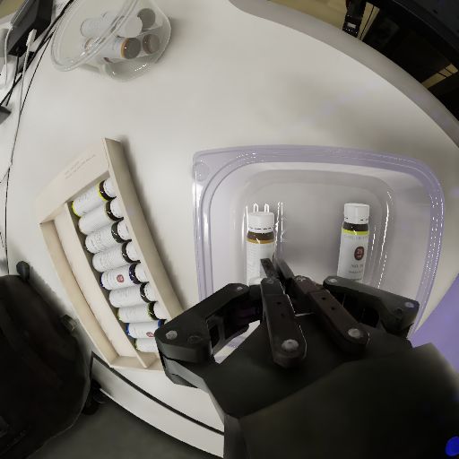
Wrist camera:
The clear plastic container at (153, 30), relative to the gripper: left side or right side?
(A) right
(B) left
(B)
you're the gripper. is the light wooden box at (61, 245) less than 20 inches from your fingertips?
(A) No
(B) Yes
(B)
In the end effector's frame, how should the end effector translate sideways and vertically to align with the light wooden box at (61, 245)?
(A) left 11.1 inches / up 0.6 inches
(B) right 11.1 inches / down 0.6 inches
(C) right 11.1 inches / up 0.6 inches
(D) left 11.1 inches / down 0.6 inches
(D)
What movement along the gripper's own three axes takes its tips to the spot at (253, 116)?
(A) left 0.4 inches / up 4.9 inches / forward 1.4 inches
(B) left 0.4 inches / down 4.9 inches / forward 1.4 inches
(A)
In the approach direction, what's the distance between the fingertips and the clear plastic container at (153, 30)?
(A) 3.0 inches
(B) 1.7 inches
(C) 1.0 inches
(C)
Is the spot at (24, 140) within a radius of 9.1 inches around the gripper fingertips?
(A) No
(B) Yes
(A)
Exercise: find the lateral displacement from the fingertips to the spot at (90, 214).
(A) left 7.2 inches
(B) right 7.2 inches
(A)
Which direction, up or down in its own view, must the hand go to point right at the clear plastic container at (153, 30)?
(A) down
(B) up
(B)
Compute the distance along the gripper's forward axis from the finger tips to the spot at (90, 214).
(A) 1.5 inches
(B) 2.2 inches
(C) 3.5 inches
(B)
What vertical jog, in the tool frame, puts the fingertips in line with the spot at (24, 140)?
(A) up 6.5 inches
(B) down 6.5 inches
(A)
